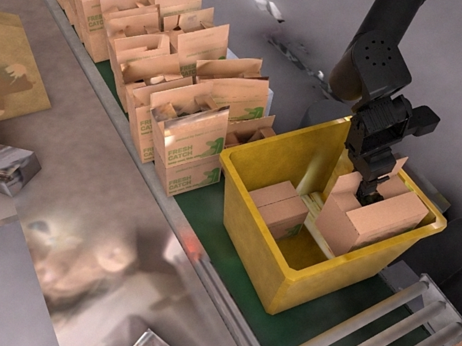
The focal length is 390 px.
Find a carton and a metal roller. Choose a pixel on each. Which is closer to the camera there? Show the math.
Carton: at (202, 128), depth ≈ 101.0 cm
Metal roller: at (377, 343), depth ≈ 80.7 cm
Depths: 80.7 < 101.0
Closer: metal roller
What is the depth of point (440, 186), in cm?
181.3
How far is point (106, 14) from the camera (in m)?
1.339
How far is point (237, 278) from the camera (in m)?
1.048
